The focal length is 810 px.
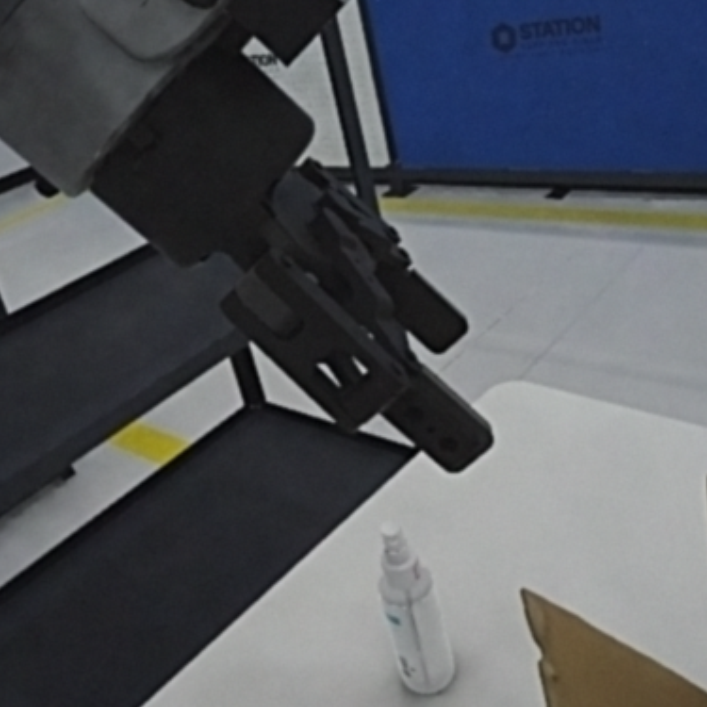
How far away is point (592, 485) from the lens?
2.506ft

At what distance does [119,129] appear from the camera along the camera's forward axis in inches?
9.68

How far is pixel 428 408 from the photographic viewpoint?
0.890 ft

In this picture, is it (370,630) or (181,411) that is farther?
(181,411)

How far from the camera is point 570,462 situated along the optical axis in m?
0.797

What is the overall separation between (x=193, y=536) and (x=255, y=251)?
0.977m

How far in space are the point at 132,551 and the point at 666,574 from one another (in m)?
0.769

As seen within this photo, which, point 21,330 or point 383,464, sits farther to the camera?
point 383,464

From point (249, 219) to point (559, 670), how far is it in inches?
8.16

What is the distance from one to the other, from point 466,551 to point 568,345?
1.460 m

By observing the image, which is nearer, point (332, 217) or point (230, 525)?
point (332, 217)

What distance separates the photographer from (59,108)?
24.3cm

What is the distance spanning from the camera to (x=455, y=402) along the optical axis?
0.278 meters

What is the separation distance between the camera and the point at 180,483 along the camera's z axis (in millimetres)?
1300

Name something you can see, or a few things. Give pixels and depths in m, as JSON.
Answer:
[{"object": "white spray bottle", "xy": [419, 649], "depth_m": 0.595}]

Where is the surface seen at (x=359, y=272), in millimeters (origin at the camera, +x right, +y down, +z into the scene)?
(2, -28, 275)

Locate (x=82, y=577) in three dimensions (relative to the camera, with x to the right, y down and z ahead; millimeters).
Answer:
(-379, 308, 1154)

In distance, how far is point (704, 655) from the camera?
0.596 meters
